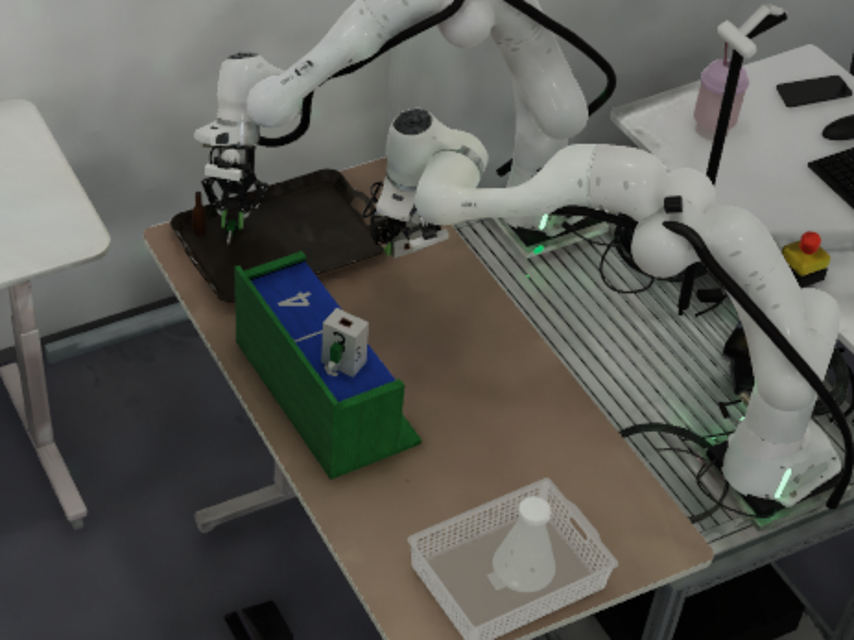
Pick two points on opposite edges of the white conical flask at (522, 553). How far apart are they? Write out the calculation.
Physical span ≈ 10.1 cm
Edges: (502, 543), (554, 570)
Apparent span = sqrt((554 - 502)^2 + (570 - 543)^2) = 59 px
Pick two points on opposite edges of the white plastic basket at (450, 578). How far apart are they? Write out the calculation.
Physical span ≈ 29.6 cm
Edges: (433, 595), (590, 523)
Apparent span = sqrt((590 - 433)^2 + (595 - 523)^2) = 173 px
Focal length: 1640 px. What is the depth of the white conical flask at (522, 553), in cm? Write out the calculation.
Distance from the camera = focal length * physical span / apparent span = 1640 * 10.1 / 59 = 280.7 cm
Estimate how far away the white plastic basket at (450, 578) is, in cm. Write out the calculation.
Distance from the camera = focal length * physical span / apparent span = 1640 * 29.6 / 173 = 280.6 cm
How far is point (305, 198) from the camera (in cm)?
346.7
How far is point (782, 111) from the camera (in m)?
3.800
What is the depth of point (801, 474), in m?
3.046
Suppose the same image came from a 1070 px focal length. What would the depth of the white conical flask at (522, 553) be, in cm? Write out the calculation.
Distance from the camera = focal length * physical span / apparent span = 1070 * 10.1 / 59 = 183.2 cm
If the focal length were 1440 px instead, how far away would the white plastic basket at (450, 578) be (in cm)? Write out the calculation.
Distance from the camera = focal length * physical span / apparent span = 1440 * 29.6 / 173 = 246.4 cm
